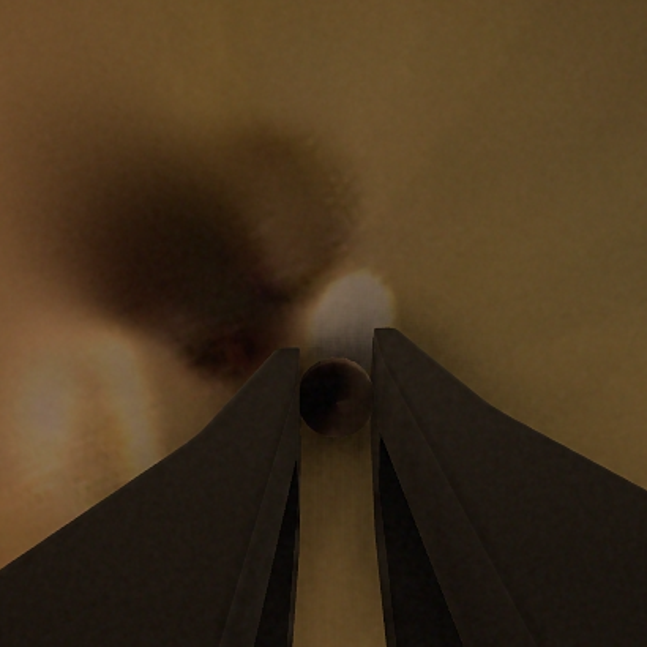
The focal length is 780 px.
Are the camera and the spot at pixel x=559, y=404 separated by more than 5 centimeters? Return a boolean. True
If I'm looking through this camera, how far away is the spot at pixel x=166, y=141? 10.3 centimeters
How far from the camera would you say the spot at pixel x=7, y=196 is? 10.5 centimeters
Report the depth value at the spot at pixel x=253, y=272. 10.5 centimeters
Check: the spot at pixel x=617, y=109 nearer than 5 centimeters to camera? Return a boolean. False
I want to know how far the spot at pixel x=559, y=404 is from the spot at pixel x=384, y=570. 3.8 centimeters
